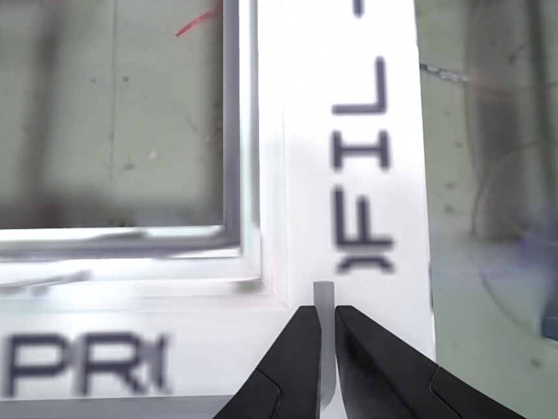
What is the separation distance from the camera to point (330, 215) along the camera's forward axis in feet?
0.38

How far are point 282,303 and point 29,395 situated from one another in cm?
7.1

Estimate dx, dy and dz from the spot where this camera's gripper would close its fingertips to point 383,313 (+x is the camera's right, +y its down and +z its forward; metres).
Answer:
(0.018, -0.001, 0.008)

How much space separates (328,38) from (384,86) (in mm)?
22

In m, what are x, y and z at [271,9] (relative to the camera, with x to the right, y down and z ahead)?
(-0.002, -0.060, 0.124)

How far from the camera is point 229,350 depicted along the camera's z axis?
111mm

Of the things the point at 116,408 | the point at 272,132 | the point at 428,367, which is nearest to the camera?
the point at 428,367

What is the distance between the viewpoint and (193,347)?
0.11 metres

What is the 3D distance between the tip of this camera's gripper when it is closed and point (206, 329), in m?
0.03

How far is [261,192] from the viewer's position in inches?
4.59

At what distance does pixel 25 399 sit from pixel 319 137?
0.11 meters

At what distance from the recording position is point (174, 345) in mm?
111

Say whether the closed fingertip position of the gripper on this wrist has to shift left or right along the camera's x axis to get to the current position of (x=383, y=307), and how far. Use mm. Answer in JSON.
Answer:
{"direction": "right", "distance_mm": 18}

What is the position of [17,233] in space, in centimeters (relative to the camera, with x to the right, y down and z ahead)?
(-11.6, 1.1, 18.6)

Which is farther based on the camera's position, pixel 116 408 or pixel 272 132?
pixel 272 132

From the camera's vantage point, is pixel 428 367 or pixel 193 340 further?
pixel 193 340

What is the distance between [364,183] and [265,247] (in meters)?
0.03

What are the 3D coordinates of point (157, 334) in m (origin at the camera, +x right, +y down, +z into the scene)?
(-0.033, 0.034, 0.112)

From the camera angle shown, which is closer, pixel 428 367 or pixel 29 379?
pixel 428 367

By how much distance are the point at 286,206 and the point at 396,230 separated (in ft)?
0.10

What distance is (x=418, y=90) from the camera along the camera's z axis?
4.67 inches

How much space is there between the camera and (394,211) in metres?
0.11

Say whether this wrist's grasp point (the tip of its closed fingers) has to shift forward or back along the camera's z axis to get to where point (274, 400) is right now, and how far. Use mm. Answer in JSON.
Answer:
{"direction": "back", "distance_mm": 44}

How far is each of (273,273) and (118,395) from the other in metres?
0.05

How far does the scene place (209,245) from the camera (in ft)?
0.60

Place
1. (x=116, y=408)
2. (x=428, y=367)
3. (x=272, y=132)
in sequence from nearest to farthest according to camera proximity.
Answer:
(x=428, y=367) → (x=116, y=408) → (x=272, y=132)

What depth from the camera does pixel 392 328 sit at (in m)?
0.11
